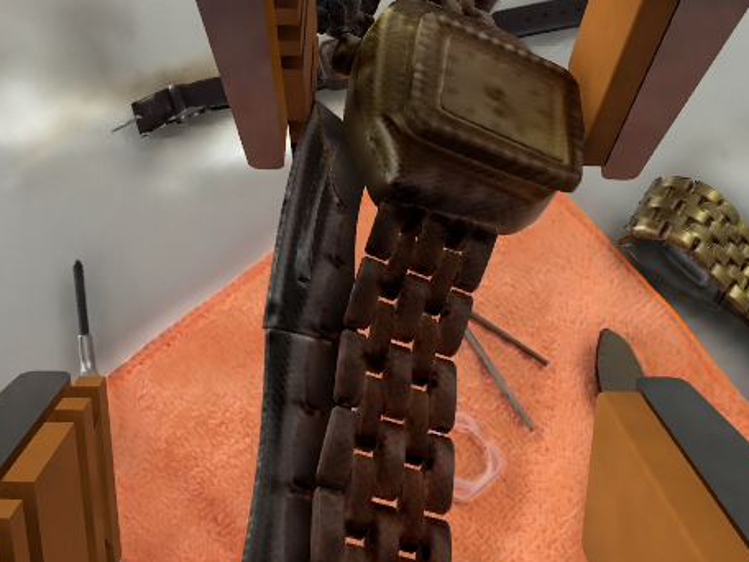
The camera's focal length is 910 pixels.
Input: What distance lies between the white plastic ring @ (465, 487) and the tips of the gripper?
Options: 3.9 inches | 8.0 inches
Output: 8.0 inches
Input: Tell me the sideways offset of the big gold watch @ (656, 242) relative to the end effector.
Options: 3.8 inches to the left | 3.8 inches to the right
Output: 3.8 inches to the right
Input: Which is closer to the end-of-arm tool, the hex key @ (505, 386) or the spot at (186, 84)?
Options: the spot at (186, 84) | the hex key @ (505, 386)
Output: the hex key @ (505, 386)
Input: My fingers vs the small screwdriver @ (84, 334): how far apart, left to right?
Options: 3.3 inches to the left | 3.3 inches to the right
Output: 3.3 inches to the left
Input: Required end-effector translation to the spot at (514, 472)?
Options: 1.9 inches to the left, then 3.9 inches down, then 7.0 inches forward | 1.9 inches to the right, then 3.9 inches up, then 7.0 inches forward | 1.9 inches to the right, then 3.9 inches down, then 7.0 inches forward | 1.9 inches to the left, then 3.9 inches up, then 7.0 inches forward
Output: 1.9 inches to the right, then 3.9 inches down, then 7.0 inches forward
Input: Suppose you drive the end effector forward by 20 inches. Would you still come up short of the small screwdriver @ (84, 334)?
Options: Yes | No
Output: No
